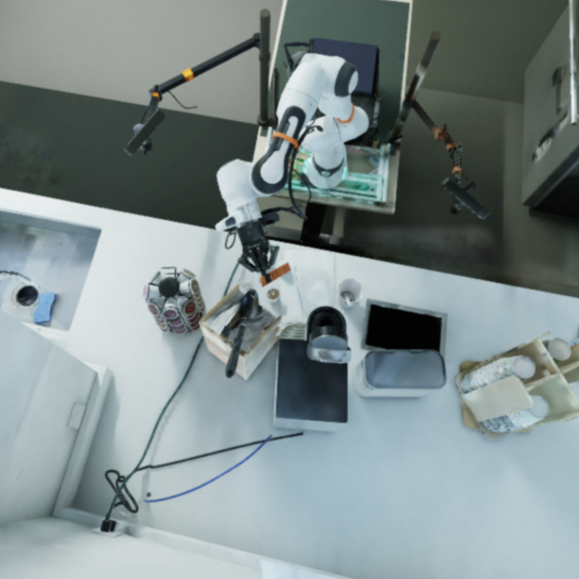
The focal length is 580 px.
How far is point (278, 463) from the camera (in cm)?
187.9
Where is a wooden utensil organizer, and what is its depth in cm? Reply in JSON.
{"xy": [258, 350], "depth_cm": 176.9}
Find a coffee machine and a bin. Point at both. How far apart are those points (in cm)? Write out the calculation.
Coffee machine: pixel (310, 347), depth ≈ 162.3 cm
Bin: pixel (419, 367), depth ≈ 178.0 cm
Difference in the image plane ≈ 36.3 cm
Depth difference = 178.0 - 162.3 = 15.7 cm
Straight-line distance = √(difference in the image plane² + depth difference²) = √(36.3² + 15.7²) = 39.5 cm
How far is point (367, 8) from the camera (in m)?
2.765
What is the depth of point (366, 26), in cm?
272.3
